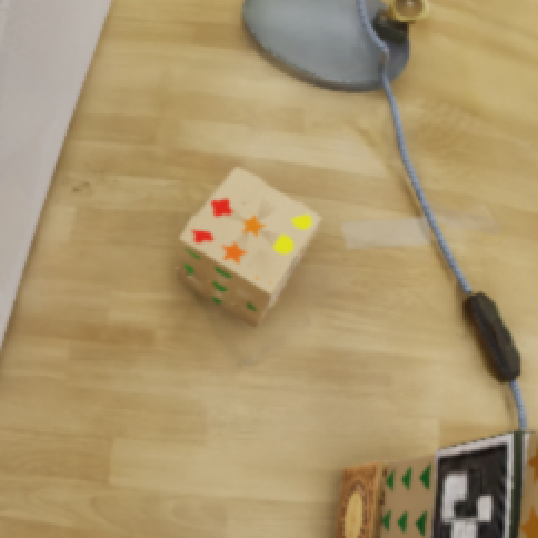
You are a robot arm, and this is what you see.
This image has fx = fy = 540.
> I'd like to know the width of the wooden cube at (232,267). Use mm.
Probably around 57 mm.
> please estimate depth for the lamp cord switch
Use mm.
It's roughly 306 mm from the lens.
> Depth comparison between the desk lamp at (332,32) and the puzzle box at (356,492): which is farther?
It would be the desk lamp.
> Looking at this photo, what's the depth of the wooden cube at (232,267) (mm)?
Close to 266 mm.
